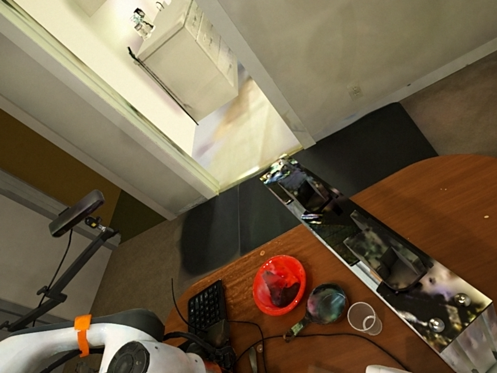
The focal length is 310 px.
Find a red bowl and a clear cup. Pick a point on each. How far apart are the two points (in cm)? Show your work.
Red bowl: pixel (291, 264), depth ≈ 76.4 cm
Clear cup: pixel (358, 311), depth ≈ 61.0 cm
Difference across the image ≈ 12.2 cm
Depth difference = 76.4 − 61.0 = 15.4 cm
Distance = √(difference across the image² + depth difference²) = √(12.2² + 15.4²) = 19.6 cm
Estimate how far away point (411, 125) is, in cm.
178.1
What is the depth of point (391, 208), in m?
0.73
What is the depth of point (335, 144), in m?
2.06
